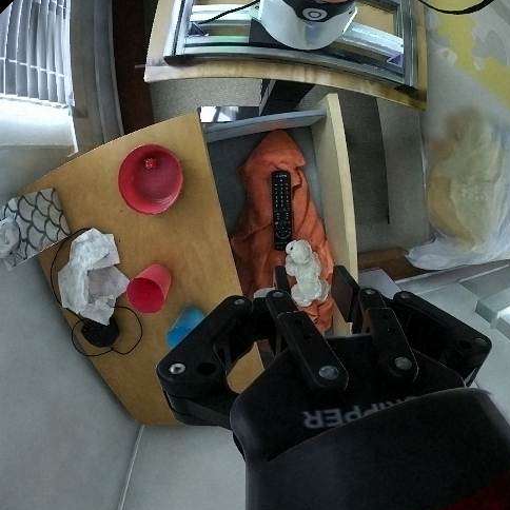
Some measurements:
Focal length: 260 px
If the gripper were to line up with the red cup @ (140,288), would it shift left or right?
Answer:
Left
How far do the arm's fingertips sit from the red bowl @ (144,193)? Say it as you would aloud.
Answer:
Three hundred eighty-nine millimetres
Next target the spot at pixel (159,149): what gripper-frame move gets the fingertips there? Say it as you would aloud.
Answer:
Two hundred five millimetres left, then one hundred fourteen millimetres up, then two hundred eighty-four millimetres forward
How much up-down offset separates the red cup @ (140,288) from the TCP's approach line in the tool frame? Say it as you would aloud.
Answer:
One hundred forty-five millimetres down
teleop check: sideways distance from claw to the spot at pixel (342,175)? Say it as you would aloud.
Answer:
One hundred forty-one millimetres right
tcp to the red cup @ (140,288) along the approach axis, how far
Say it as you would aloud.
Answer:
Two hundred sixty-eight millimetres
